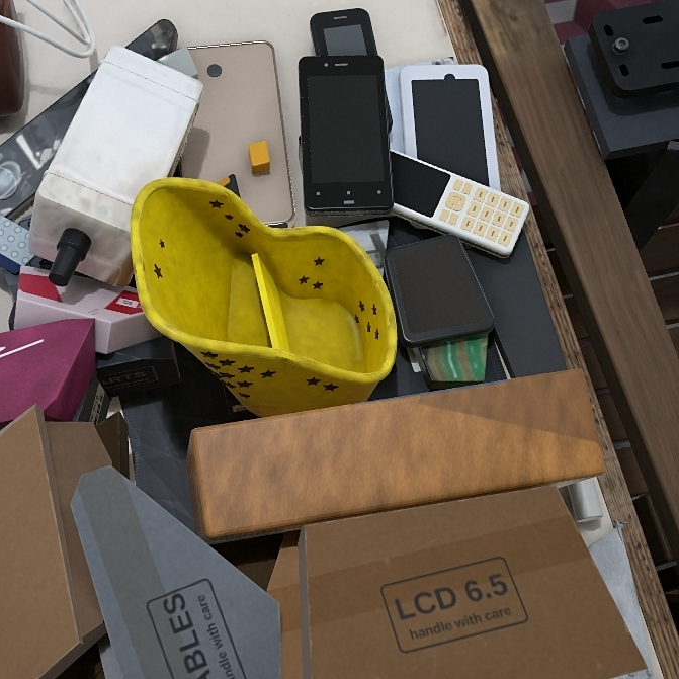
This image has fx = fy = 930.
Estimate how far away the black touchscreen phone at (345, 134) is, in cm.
64.5
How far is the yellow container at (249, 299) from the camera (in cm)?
55.8
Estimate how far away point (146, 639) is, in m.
0.469
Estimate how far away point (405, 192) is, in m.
0.650
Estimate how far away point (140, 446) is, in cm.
61.8
